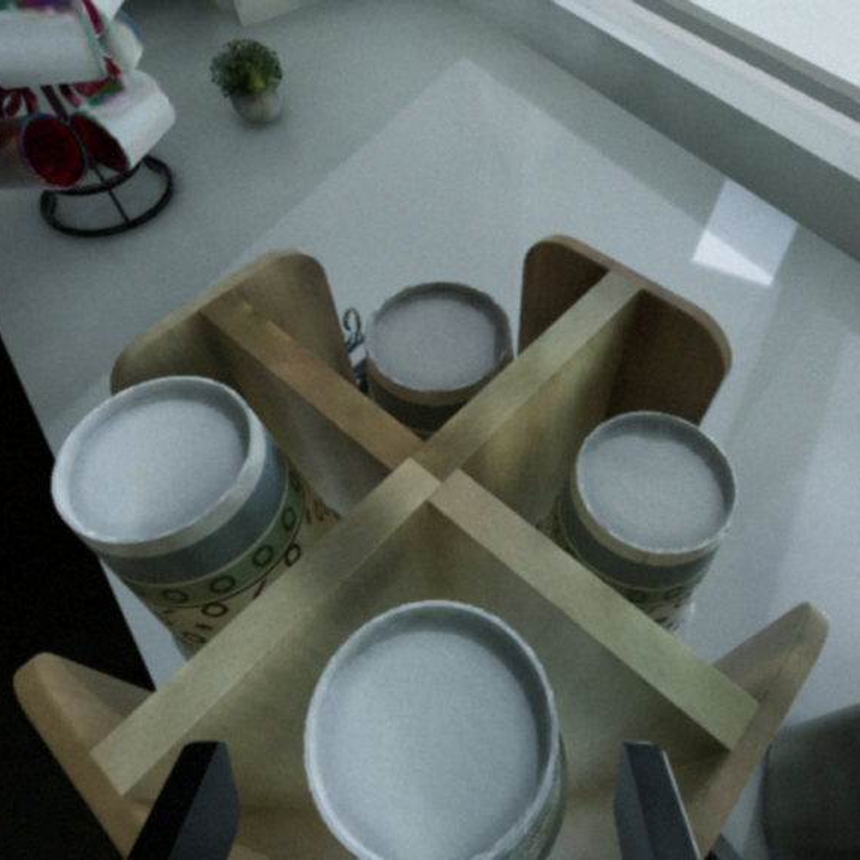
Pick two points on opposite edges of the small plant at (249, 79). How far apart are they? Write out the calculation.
Real size ~ 10.7 cm
Opposite edges: (226, 96), (278, 59)
Apparent size = sqrt((278 - 226)**2 + (96 - 59)**2) = 64 px
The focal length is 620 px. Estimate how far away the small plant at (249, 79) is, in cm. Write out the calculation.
Depth = focal length * real size / apparent size = 620 * 10.7 / 64 = 103.7 cm
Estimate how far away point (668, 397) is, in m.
0.254
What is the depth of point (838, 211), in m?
0.881
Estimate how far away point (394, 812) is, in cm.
14.0
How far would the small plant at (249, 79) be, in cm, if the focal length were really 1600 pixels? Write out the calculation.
Depth = focal length * real size / apparent size = 1600 * 10.7 / 64 = 267.5 cm
